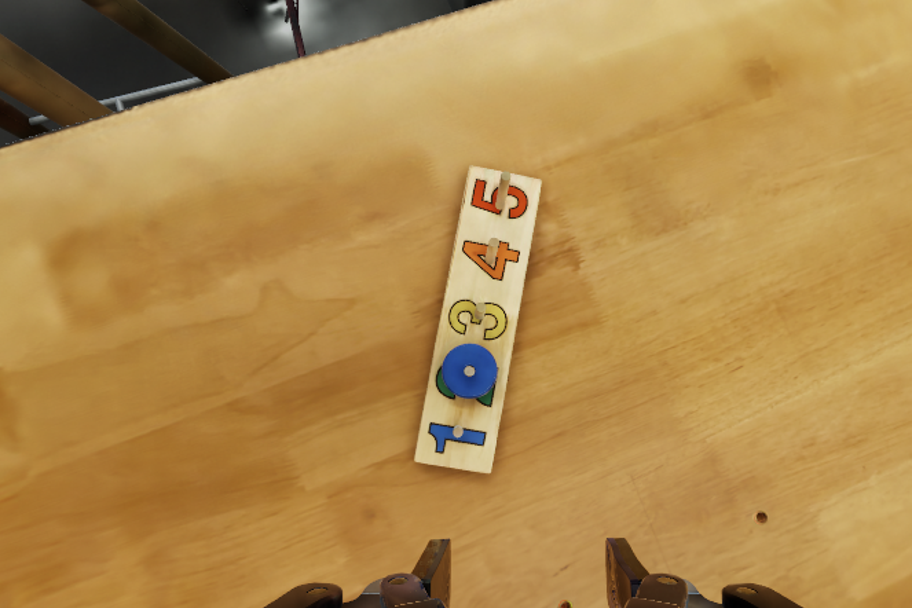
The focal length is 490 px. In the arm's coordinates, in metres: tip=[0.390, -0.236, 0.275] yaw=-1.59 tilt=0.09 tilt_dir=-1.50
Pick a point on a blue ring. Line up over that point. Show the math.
Blue ring: at (449, 374)
Spot straight below the gripper: (499, 472)
Offset right in the image ≈ -0.035 m
Offset up in the image ≈ 0.069 m
Image right, in the arm's axes = (cos(yaw), sin(yaw)) = (cos(-1.59), sin(-1.59)) = (-0.019, -1.000)
Image up, in the arm's axes = (-sin(yaw), cos(yaw)) = (1.000, -0.019)
Move = offset right · image right + offset up · image up = -0.035 · (-0.019, -1.000) + 0.069 · (1.000, -0.019) = (0.070, 0.034) m
Target = tip + move = (0.390, -0.236) + (0.070, 0.034) = (0.460, -0.202) m
Length of the move = √(0.070² + 0.034²) = 0.078 m
Lined up to begin with (within 0.02 m)? 0.078 ≥ 0.02, so no
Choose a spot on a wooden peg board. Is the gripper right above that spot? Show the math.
Wooden peg board: at (478, 246)
Spot straight below the gripper: (499, 472)
Offset right in the image ≈ -0.016 m
Offset up in the image ≈ 0.162 m
Image right, in the arm's axes = (cos(yaw), sin(yaw)) = (cos(-1.59), sin(-1.59)) = (-0.019, -1.000)
Image up, in the arm's axes = (-sin(yaw), cos(yaw)) = (1.000, -0.019)
Move = offset right · image right + offset up · image up = -0.016 · (-0.019, -1.000) + 0.162 · (1.000, -0.019) = (0.162, 0.013) m
Target = tip + move = (0.390, -0.236) + (0.162, 0.013) = (0.552, -0.223) m
Length of the move = √(0.162² + 0.013²) = 0.163 m
Lined up (within 0.02 m)? 0.163 ≥ 0.02, so no
